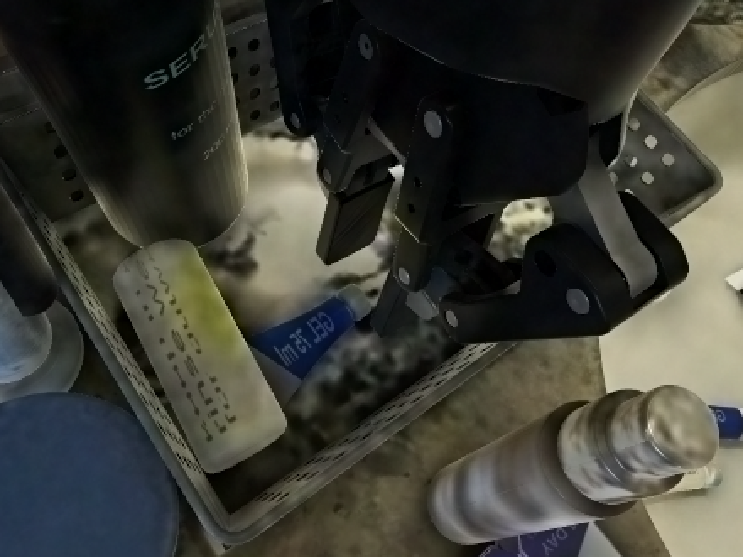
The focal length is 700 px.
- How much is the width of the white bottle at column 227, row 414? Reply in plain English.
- A grasp on the white bottle at column 227, row 414 requires a jaw opening of about 1.2 inches.
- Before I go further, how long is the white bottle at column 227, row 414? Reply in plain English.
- Along its longest axis, the white bottle at column 227, row 414 measures 3.1 inches.
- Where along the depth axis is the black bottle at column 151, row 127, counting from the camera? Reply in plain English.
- The depth at the black bottle at column 151, row 127 is 7.7 inches.
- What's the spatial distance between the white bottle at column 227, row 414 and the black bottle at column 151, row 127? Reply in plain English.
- distance from the white bottle at column 227, row 414 to the black bottle at column 151, row 127 is roughly 3.6 inches
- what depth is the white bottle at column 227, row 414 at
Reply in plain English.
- The distance between the lens and the white bottle at column 227, row 414 is 8.6 inches.
